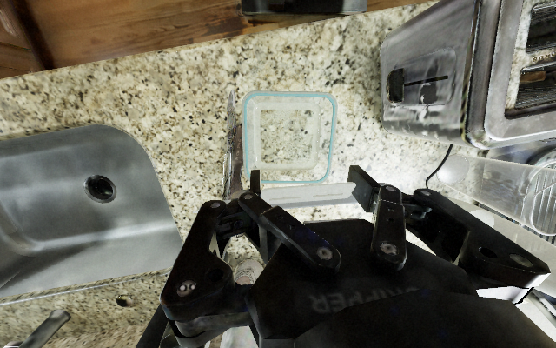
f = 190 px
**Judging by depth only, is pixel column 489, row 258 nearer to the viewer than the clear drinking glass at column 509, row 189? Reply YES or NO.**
YES.

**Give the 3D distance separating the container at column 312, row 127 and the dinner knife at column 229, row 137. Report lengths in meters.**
0.168 m.

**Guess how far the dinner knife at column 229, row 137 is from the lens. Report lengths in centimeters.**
39.2 cm.

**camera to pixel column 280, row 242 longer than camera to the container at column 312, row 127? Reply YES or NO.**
NO.

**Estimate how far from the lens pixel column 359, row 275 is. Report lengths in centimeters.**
7.1 cm.

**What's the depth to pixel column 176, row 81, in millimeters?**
360 mm.

